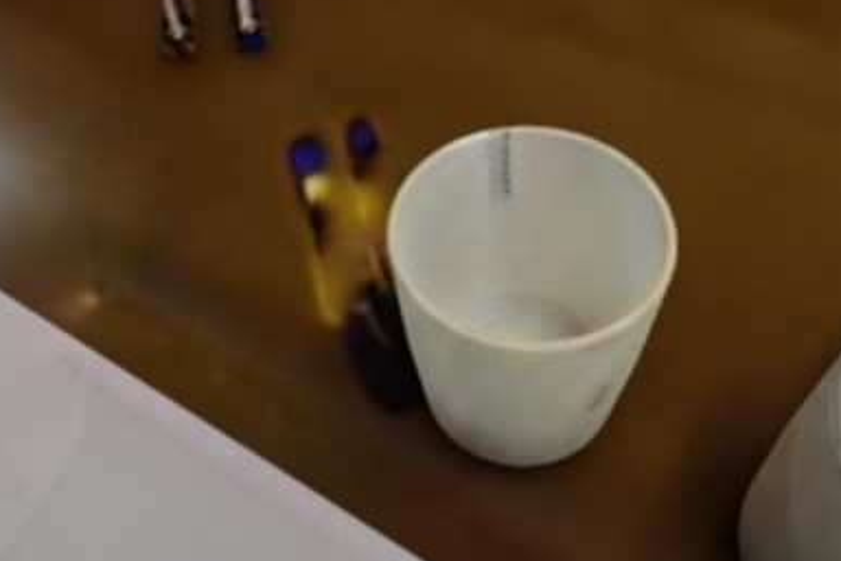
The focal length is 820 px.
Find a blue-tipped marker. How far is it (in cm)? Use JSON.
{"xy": [250, 12], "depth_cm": 43.1}
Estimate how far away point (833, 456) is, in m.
0.192
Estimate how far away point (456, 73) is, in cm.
41.8
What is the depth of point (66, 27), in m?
0.456
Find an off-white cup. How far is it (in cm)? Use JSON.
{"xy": [577, 261], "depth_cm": 29.0}
